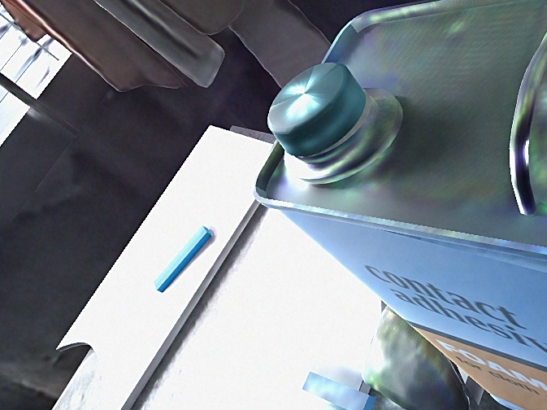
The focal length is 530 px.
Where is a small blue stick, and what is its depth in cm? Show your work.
Pixel: (192, 251)
Edges: (156, 289), (208, 229)
Span in the image = √((208 − 156)² + (289 − 229)²) = 79 px
True span ≈ 10.7 cm
Depth = focal length × true span ÷ span in the image = 530 × 10.7 ÷ 79 = 71.8 cm
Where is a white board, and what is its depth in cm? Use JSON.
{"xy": [227, 170], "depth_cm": 78.7}
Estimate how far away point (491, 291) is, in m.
0.18
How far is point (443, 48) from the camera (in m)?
0.21
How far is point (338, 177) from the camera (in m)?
0.21
